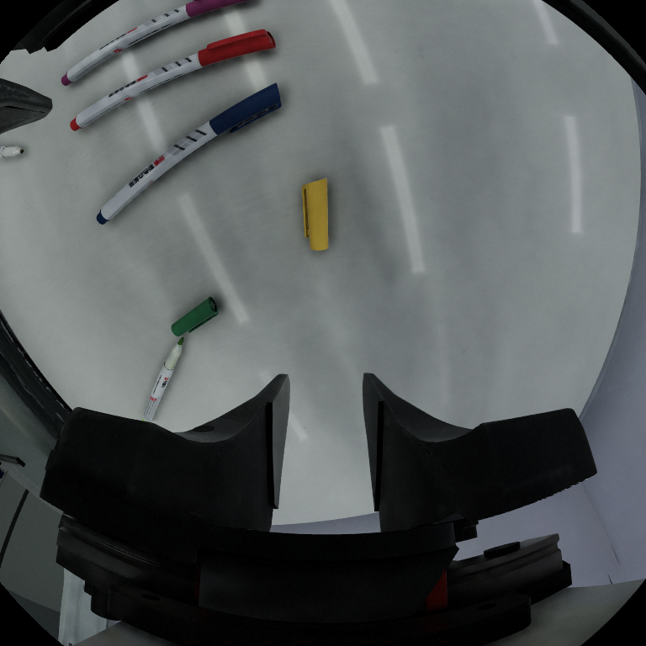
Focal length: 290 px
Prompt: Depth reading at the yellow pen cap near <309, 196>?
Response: 14.6 centimeters, roughly.

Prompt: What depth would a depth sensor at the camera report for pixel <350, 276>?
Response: I'd estimate 18.4 centimeters.

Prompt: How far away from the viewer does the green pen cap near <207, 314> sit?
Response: I'd estimate 18.1 centimeters.

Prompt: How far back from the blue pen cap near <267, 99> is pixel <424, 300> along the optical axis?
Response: Around 8.2 centimeters deeper.

